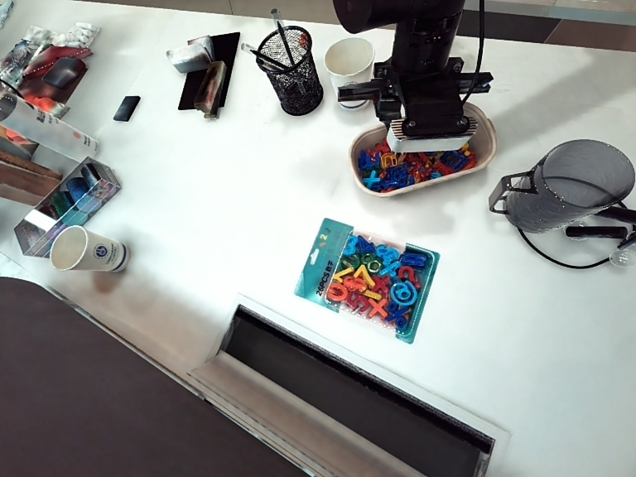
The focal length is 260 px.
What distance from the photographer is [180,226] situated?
473 millimetres

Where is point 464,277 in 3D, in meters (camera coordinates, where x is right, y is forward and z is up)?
(0.195, 0.345, -0.052)

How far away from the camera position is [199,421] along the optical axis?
31.9 cm

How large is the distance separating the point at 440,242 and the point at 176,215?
0.453 m

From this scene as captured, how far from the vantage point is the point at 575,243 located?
0.326m

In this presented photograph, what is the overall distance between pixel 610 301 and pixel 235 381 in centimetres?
48.1

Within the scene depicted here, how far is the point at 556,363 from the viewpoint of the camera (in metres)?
0.300

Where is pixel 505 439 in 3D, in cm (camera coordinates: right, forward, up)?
(21.2, 29.3, -22.7)

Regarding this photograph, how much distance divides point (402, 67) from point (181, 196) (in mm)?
423

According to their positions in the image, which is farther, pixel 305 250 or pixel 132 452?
pixel 305 250

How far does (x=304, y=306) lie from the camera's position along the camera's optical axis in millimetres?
384

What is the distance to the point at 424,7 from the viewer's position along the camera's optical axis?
20.8 cm

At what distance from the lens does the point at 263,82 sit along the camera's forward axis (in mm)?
516

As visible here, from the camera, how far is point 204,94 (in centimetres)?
49.0

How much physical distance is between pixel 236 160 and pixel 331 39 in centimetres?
30.1

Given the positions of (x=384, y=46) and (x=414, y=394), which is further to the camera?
(x=384, y=46)

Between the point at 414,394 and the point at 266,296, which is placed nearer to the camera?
the point at 414,394
